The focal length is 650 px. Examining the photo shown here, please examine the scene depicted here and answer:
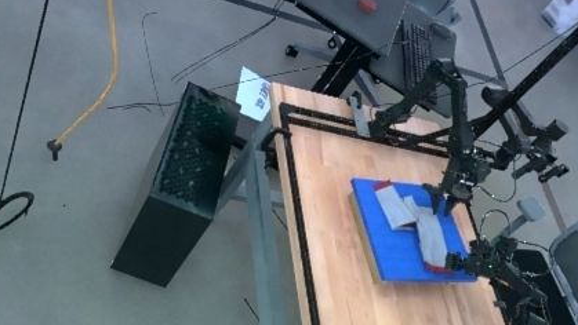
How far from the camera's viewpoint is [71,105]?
115.74 inches

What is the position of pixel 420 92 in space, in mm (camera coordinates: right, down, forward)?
(438, -233, 2193)

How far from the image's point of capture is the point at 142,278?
254.9 centimetres

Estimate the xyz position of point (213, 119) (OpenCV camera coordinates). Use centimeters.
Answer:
(-29.2, -16.7, 249.5)

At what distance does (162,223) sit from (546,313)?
126.6 cm

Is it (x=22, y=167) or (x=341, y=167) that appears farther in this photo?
(x=22, y=167)

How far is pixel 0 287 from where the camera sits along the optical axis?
7.600 feet

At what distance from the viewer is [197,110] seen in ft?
8.153

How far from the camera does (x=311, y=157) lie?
2.201 m

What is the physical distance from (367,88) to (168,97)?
118.9cm

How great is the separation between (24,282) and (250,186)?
2.978 feet

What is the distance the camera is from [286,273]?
115.36 inches

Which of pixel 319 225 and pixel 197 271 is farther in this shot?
pixel 197 271

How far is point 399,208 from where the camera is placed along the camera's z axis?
207.2 cm

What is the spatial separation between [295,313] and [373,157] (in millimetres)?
872

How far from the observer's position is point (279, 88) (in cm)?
233.8

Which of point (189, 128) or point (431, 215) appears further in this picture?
point (189, 128)
